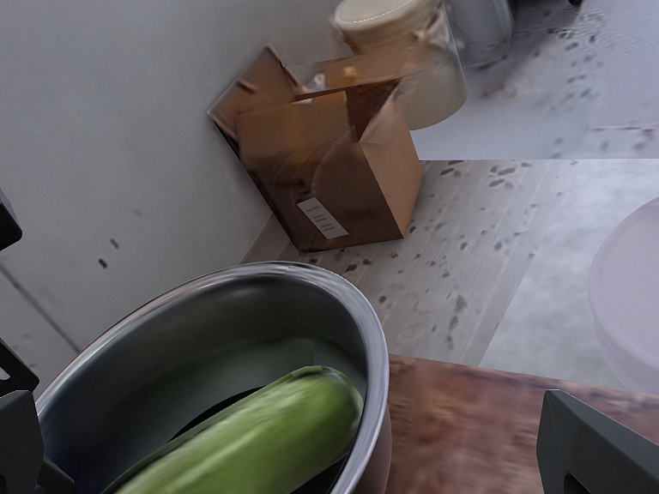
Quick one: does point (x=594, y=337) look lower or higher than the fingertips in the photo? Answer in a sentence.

In the photo, point (x=594, y=337) appears higher than the fingertips.

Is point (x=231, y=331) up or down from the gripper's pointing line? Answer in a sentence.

It's down in the gripper's frame.

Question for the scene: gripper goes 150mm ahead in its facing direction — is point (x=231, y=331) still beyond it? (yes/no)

yes

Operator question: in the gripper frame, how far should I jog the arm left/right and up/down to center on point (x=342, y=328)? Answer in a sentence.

It's 16mm to the right and 169mm down in the gripper's frame.

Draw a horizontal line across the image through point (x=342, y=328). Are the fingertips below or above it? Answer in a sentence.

In the image, the fingertips are below point (x=342, y=328).

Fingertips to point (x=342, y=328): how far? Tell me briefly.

344mm.

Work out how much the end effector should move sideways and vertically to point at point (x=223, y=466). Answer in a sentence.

Correction is 53mm to the left and 210mm down.

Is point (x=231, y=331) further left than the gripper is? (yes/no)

yes

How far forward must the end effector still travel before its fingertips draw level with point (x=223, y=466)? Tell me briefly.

217mm more.

